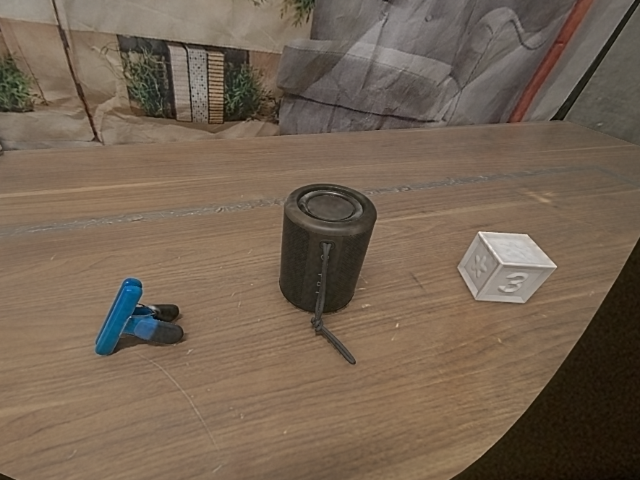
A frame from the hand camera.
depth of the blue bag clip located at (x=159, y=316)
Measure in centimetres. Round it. ~24 cm
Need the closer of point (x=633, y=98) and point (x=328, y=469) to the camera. Point (x=328, y=469)
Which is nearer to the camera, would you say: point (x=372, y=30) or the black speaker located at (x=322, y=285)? The black speaker located at (x=322, y=285)
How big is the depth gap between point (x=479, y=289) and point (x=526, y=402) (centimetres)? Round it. ~8 cm
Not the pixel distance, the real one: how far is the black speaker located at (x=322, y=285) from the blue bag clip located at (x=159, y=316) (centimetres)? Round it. ~15 cm
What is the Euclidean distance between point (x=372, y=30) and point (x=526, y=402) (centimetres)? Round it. ~67 cm
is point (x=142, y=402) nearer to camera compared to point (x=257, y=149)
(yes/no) Yes
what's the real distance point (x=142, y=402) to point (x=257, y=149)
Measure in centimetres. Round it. ~51 cm
